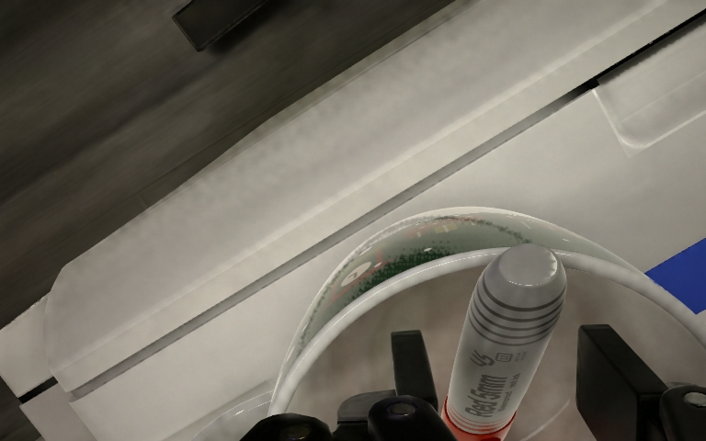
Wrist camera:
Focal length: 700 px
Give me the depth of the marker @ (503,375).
0.16 m
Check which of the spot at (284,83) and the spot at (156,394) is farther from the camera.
the spot at (284,83)
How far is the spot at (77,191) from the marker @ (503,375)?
1.21 m
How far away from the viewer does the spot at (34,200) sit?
1.25 m
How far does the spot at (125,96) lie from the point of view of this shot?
1.21 m
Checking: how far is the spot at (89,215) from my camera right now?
1.26 m
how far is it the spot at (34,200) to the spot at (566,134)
1.20 m
